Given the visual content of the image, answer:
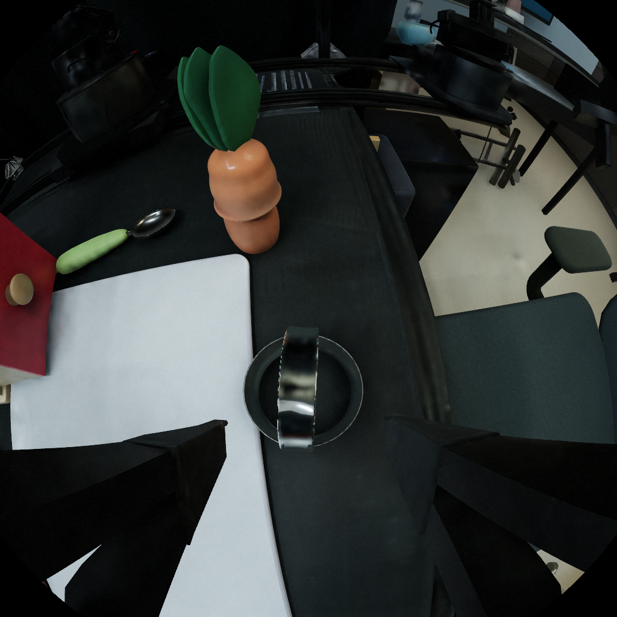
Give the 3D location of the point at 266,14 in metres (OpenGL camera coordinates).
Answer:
(-0.070, 0.486, -0.232)

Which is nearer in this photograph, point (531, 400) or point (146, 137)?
point (146, 137)

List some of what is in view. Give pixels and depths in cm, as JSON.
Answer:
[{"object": "small silver container", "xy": [300, 438], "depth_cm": 8.0}, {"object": "orange carrot", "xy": [215, 114], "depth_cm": 8.7}]

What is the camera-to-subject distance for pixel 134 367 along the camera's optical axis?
146mm

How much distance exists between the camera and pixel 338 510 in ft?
0.399

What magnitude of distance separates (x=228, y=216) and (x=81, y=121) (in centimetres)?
29.5

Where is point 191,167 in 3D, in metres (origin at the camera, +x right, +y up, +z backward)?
(-0.116, 0.141, -0.218)

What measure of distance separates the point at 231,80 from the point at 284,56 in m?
0.437

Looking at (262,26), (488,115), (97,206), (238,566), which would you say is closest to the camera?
(238,566)

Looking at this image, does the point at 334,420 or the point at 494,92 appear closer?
the point at 334,420

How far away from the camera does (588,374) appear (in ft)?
0.947

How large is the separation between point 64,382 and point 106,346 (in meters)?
0.058

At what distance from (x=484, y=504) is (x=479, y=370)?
1.175 ft

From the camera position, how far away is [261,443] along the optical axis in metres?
0.137

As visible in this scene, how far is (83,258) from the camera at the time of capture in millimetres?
168

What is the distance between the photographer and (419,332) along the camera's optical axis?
0.524ft

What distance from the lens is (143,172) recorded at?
22.3cm

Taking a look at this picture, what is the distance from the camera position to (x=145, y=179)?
21.8cm
